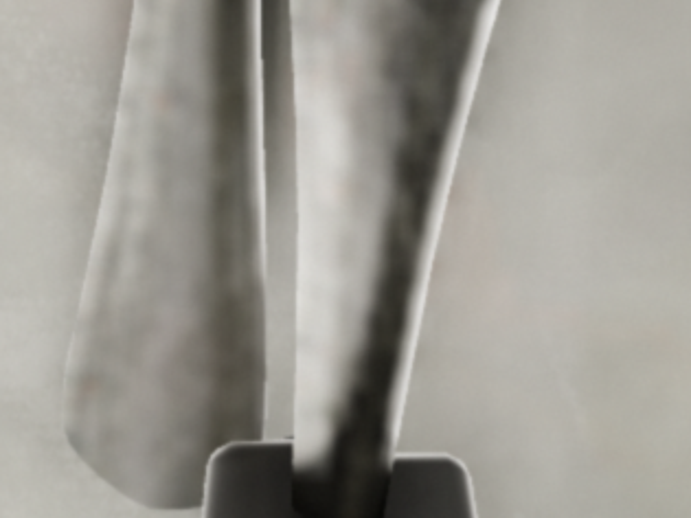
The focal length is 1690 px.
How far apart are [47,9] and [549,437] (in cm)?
5.1

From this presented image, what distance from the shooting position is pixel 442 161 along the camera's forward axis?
7.8cm

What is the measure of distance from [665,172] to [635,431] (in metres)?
0.028

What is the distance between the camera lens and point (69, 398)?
14.8cm

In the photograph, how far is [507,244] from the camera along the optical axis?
0.120 meters

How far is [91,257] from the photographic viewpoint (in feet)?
0.439

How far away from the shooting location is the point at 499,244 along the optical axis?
12.0 centimetres

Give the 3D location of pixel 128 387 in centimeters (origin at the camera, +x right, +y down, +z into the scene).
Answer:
(-1.8, 1.1, 14.3)

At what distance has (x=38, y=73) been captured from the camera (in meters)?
0.122

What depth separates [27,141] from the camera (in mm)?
128

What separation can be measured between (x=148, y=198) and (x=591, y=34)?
3.7cm

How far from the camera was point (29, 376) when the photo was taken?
15.2 cm

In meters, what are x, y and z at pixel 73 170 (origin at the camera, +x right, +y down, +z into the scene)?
(-0.021, -0.007, 0.129)

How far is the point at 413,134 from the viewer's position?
0.077 meters

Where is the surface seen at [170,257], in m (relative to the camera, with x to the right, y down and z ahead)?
(-0.013, 0.000, 0.129)

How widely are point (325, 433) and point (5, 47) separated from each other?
0.044m

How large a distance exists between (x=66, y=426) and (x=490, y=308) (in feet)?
0.149
